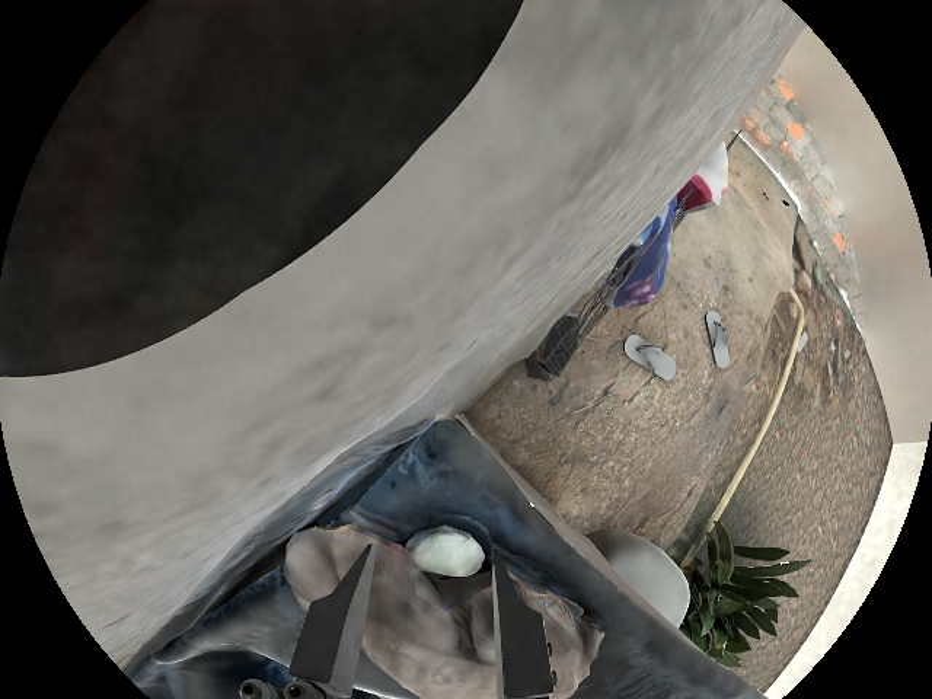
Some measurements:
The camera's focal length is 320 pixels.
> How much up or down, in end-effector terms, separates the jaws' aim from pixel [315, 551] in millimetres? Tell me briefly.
Estimate: 22 mm down.
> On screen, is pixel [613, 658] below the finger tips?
Yes.
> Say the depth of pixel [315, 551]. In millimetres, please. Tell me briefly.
It's roughly 119 mm from the lens.
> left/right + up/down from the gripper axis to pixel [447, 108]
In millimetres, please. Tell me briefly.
That's 4 mm right and 174 mm up.
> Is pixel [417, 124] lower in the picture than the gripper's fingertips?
No.
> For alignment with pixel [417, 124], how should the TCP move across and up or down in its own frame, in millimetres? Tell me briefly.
Go 10 mm left and 163 mm up.
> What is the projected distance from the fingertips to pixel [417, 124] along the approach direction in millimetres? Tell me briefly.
Still 72 mm.
